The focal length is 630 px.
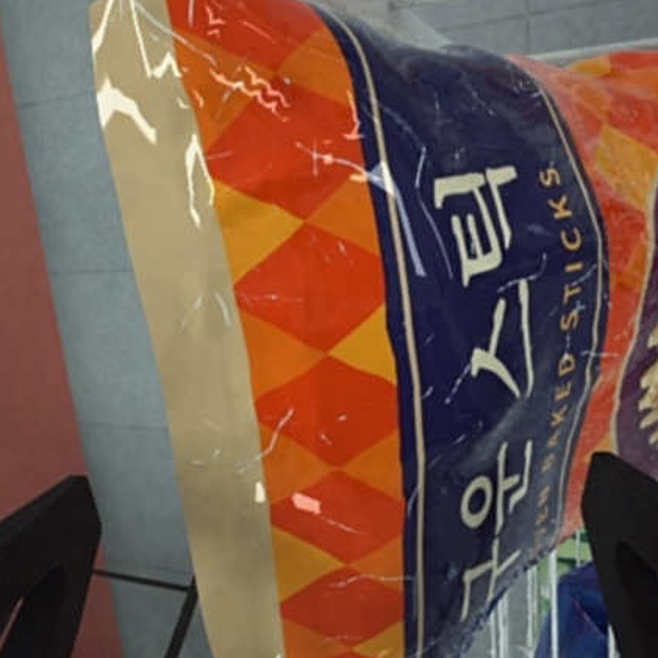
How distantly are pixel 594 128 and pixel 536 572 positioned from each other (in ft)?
2.68

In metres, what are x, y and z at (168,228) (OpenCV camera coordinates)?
(-0.028, -0.017, 0.111)

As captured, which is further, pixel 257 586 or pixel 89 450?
pixel 89 450

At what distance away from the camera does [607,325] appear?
0.13m

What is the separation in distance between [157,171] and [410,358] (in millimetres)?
55

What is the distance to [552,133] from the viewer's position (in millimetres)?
127

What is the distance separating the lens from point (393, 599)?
5.24 inches

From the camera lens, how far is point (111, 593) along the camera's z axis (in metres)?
1.76

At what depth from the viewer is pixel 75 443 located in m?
1.67

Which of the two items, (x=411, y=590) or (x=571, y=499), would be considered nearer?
(x=411, y=590)

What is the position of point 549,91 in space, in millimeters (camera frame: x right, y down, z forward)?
(47, -51, 134)

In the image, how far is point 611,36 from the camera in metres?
0.98

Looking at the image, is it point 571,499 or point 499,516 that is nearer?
point 499,516

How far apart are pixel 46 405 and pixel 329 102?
5.776 feet

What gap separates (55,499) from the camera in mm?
102

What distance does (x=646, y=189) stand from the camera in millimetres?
146

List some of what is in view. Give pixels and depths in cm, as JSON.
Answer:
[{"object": "orange snack bag", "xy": [357, 288], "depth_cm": 11.0}]

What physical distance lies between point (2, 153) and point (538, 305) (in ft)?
5.52
